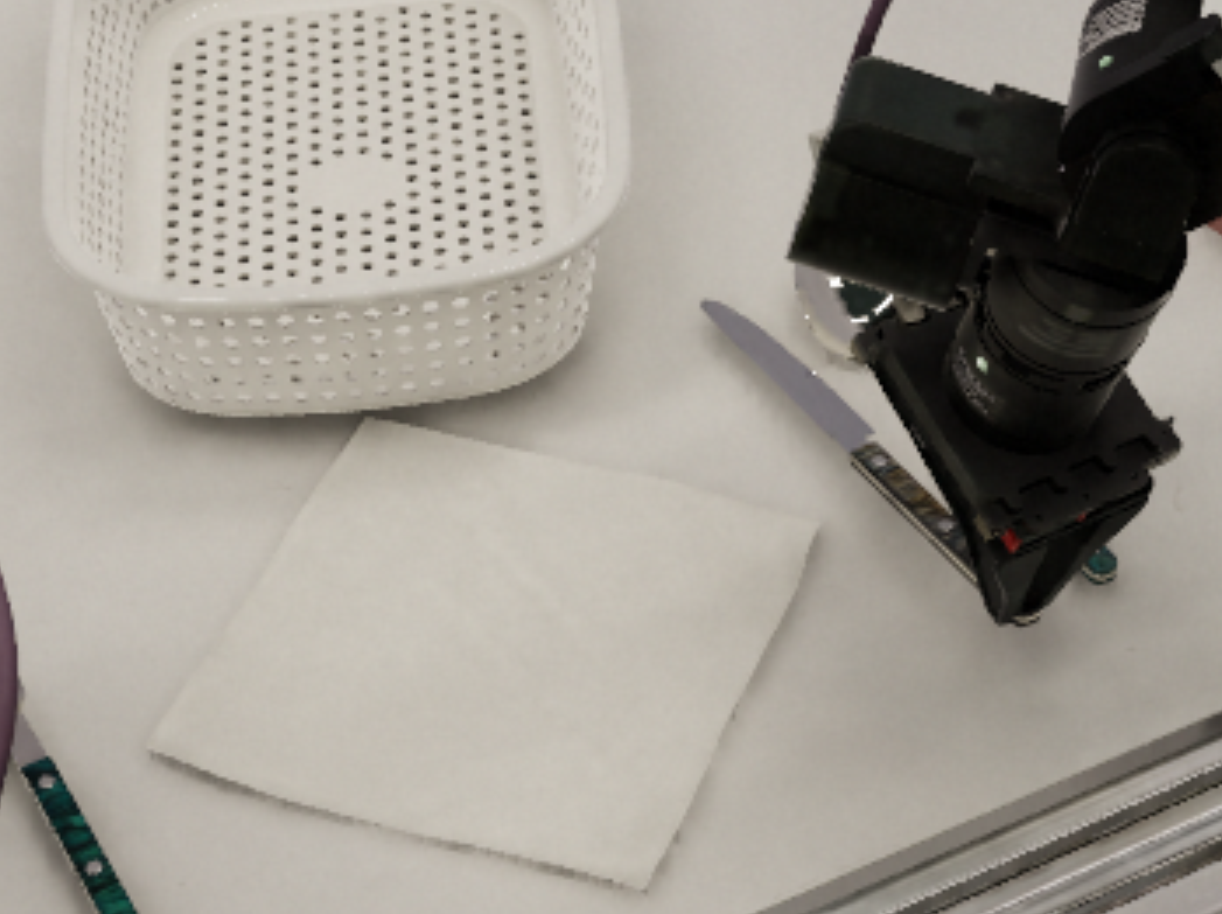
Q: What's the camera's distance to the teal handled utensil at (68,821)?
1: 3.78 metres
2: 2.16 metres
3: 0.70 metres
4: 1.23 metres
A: 4
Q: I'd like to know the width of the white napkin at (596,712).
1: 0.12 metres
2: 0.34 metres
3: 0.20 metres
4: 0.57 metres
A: 3
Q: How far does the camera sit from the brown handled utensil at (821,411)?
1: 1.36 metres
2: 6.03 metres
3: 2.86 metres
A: 1
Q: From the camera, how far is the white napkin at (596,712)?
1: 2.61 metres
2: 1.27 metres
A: 2
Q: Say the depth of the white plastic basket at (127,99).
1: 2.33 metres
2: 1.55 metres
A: 2
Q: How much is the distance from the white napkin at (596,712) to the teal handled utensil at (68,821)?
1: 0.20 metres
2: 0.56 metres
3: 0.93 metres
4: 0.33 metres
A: 1
